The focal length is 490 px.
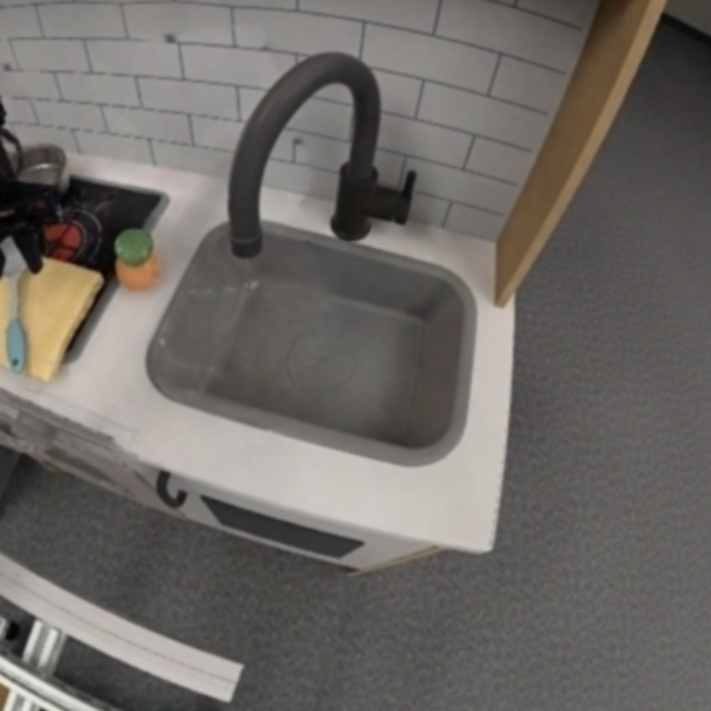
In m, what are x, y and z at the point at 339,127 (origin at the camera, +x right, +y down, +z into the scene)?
(-0.010, -0.186, 0.369)

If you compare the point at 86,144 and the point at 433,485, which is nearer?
the point at 433,485

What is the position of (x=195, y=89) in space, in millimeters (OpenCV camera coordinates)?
(-132, -225, 353)

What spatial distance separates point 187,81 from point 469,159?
0.248 meters

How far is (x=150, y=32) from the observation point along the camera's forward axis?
30.5cm

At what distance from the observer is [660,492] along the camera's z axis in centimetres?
103.4

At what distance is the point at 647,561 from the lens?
0.948 m

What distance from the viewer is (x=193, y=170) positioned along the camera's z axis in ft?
1.440

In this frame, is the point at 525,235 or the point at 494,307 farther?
the point at 494,307

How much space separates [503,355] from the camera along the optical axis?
389 mm

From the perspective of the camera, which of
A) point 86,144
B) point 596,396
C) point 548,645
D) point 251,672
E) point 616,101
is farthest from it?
point 596,396

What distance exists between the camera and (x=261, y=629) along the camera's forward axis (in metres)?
0.803

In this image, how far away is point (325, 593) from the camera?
854 millimetres

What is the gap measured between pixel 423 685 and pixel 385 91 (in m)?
0.958

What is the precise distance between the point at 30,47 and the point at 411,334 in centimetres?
46.8

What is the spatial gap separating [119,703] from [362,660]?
0.462 meters

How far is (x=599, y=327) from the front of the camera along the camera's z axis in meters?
1.242
